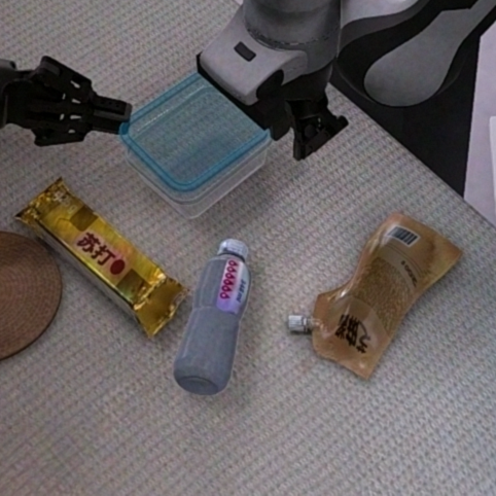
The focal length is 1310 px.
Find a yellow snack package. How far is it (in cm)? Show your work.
Pixel: (78, 240)
Endpoints: (85, 275), (121, 235)
Span in pixels = sqrt((121 - 85)^2 + (275 - 235)^2) = 54 px
Actual span: about 5.9 cm
Depth = focal length * actual span / span in pixels = 1310 * 5.9 / 54 = 143.1 cm
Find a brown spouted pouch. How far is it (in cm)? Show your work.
Pixel: (425, 255)
Endpoints: (327, 358), (427, 226)
Span in pixels = sqrt((427 - 327)^2 + (358 - 226)^2) = 166 px
Actual span: about 18.3 cm
Depth = focal length * actual span / span in pixels = 1310 * 18.3 / 166 = 144.4 cm
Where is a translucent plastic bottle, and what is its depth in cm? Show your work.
Pixel: (205, 342)
Endpoints: (196, 394), (231, 253)
Span in pixels = sqrt((231 - 196)^2 + (394 - 253)^2) = 145 px
Actual span: about 15.0 cm
Depth = focal length * actual span / span in pixels = 1310 * 15.0 / 145 = 135.5 cm
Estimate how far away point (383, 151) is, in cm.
149.2
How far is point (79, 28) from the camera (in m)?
1.60
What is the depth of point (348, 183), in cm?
146.6
